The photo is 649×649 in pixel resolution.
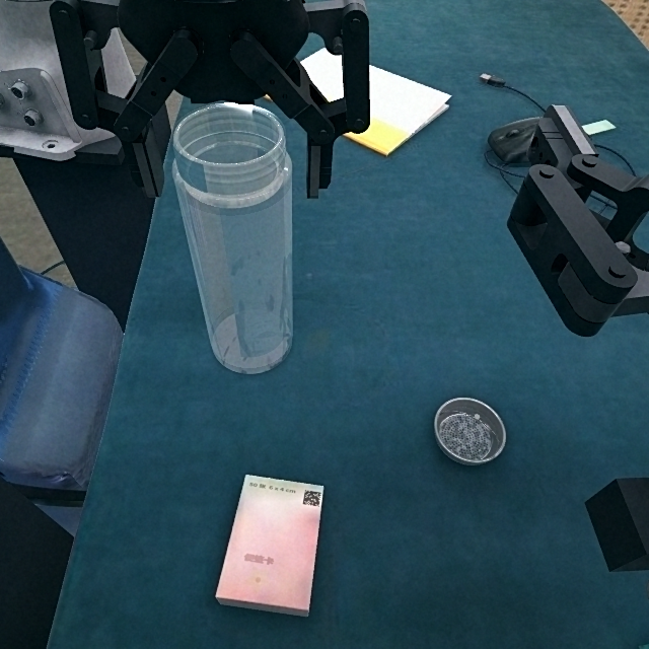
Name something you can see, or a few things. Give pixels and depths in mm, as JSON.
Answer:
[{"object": "small pale pink box", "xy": [283, 545], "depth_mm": 308}, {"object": "small round metal strainer", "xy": [460, 427], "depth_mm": 387}, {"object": "clear bottle", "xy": [236, 199], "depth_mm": 271}]

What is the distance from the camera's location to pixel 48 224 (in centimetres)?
66.2

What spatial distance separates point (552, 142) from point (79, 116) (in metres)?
0.219

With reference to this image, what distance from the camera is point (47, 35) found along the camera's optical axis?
0.491 metres

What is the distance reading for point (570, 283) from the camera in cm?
16.4

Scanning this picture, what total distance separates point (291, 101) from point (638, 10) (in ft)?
3.615

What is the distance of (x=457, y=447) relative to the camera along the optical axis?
1.236 feet

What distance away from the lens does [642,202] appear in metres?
0.173

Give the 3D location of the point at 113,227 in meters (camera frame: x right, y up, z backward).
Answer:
(-0.271, 0.124, -0.660)

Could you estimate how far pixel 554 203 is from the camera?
171 millimetres

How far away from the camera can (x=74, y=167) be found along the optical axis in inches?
23.22

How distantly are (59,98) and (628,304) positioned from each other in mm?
557

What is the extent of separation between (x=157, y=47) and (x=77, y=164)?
1.361ft

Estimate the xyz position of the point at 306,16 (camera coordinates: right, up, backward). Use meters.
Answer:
(-0.008, 0.136, -0.228)

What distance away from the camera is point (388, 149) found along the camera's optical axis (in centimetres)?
59.7

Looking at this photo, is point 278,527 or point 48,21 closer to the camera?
point 278,527

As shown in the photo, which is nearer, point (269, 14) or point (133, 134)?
point (269, 14)

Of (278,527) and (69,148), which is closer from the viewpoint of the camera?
(278,527)
